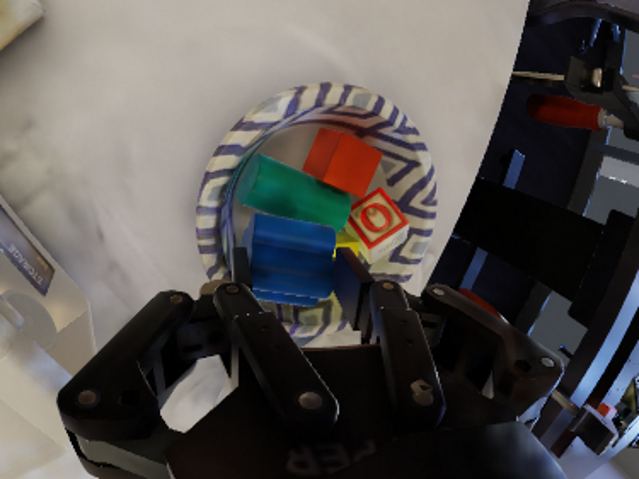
### Quick one: depth of pixel [409, 273]?
roughly 244 millimetres

### Quick one: depth of pixel [50, 382]?
roughly 95 millimetres

### Quick one: depth of the blue block located at [300, 251]?
roughly 175 millimetres

### Quick one: depth of pixel [118, 302]?
roughly 214 millimetres

### Quick one: depth of pixel [264, 387]?
roughly 78 millimetres

### Quick one: depth of pixel [414, 58]?
roughly 236 millimetres

### Compute the depth of pixel [622, 271] in camera coordinates.
roughly 188 millimetres

### What's the depth to pixel [188, 224]?
roughly 216 millimetres

